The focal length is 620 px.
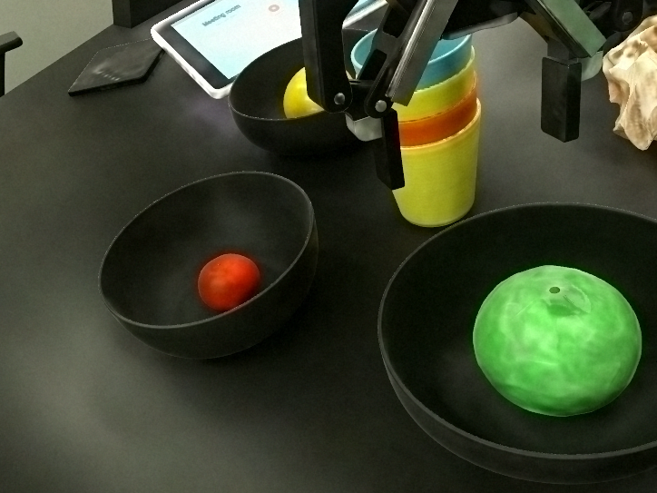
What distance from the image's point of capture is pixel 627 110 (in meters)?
0.482

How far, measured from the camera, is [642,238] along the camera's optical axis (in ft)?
1.221

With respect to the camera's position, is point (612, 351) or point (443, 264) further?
point (443, 264)

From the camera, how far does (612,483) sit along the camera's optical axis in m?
0.328

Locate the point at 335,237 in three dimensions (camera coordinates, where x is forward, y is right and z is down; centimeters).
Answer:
(52.3, 0.4, -0.7)

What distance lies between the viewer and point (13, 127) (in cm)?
89.5

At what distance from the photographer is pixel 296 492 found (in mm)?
358

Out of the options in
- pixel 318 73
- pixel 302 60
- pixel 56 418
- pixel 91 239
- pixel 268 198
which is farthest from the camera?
pixel 302 60

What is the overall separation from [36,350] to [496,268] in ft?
1.230

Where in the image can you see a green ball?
[518, 346]

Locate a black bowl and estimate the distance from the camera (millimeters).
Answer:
[149,257], 505 millimeters

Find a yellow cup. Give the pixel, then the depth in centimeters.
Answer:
(433, 165), 45.1 centimeters

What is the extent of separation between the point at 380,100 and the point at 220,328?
0.598ft

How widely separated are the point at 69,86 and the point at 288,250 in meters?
0.640

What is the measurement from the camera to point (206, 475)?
379 mm

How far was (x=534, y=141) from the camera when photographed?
554 millimetres

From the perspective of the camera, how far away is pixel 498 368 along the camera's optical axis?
0.332 meters

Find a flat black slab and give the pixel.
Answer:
(129, 67)

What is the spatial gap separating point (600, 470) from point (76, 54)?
3.452 ft

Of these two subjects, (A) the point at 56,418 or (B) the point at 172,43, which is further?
(B) the point at 172,43

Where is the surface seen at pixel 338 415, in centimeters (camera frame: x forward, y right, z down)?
(39.2, 0.6, 10.7)
